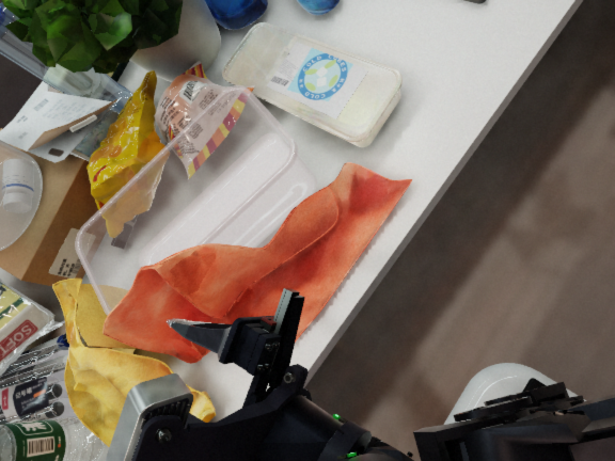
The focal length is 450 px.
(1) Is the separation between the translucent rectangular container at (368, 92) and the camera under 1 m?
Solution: Yes.
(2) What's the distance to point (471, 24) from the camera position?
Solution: 0.53 m.
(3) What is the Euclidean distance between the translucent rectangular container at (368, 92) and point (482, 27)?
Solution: 0.16 m.
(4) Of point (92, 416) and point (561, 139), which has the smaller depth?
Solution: Point (92, 416).
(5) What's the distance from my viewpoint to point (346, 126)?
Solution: 0.52 m.
